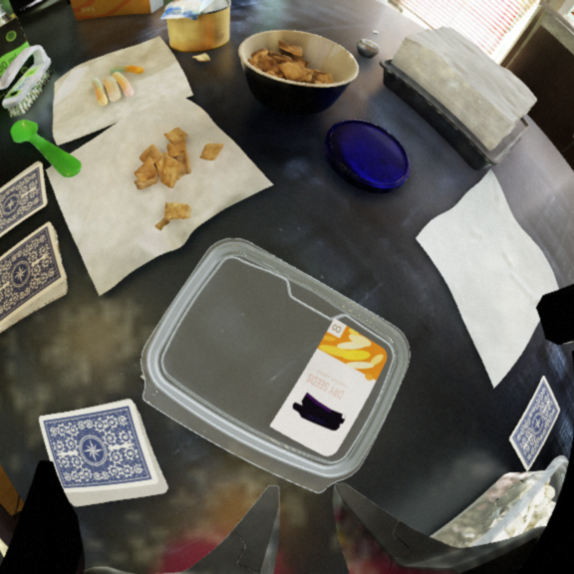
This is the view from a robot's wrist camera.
Reaching the white napkin at (478, 288) means the fingers travel 18.2 centimetres right, 8.2 centimetres up and 14.3 centimetres forward.
Along the tool axis, the bowl at (324, 97) sits beyond the tool tip by 12.2 centimetres.
Lining my fingers up with the paper sheet at (78, 119) takes a sideways move of 23.1 centimetres left.
The end effector points straight at the clear lid at (275, 397) after shifting 1.1 centimetres left and 0.8 centimetres up.
